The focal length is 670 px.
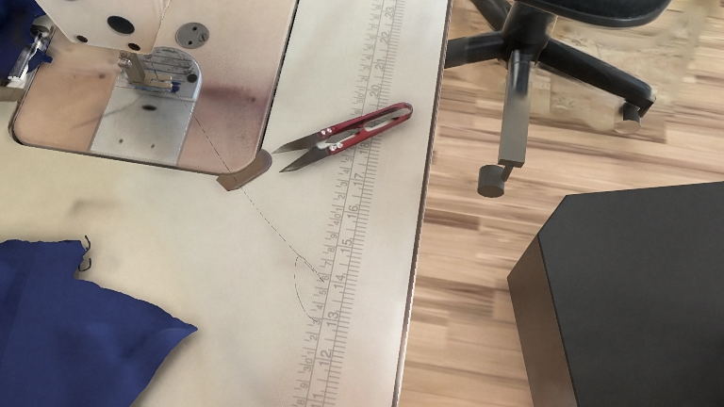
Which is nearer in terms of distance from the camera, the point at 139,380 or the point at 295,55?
the point at 139,380

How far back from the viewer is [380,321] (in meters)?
0.428

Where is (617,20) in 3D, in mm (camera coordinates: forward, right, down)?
(945, 359, -257)

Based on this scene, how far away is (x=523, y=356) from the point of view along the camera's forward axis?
116.3 cm

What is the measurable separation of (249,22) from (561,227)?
26.56 inches

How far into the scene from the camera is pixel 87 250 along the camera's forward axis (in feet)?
1.421

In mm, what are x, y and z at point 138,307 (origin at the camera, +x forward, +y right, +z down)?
(423, -141, 66)

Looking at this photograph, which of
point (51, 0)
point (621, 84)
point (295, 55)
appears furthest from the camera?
point (621, 84)

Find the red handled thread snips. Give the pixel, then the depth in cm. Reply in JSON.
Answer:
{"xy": [316, 154], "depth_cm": 47.4}

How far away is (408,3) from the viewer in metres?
0.539

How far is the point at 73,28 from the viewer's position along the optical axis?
415 millimetres

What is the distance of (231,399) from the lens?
1.327 ft

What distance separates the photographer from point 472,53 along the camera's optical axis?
1.296 meters

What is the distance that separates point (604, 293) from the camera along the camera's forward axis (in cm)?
99.9

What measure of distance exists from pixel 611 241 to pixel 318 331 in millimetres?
737

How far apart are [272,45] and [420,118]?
0.129 meters

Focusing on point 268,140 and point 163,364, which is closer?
point 163,364

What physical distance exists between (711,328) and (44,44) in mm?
936
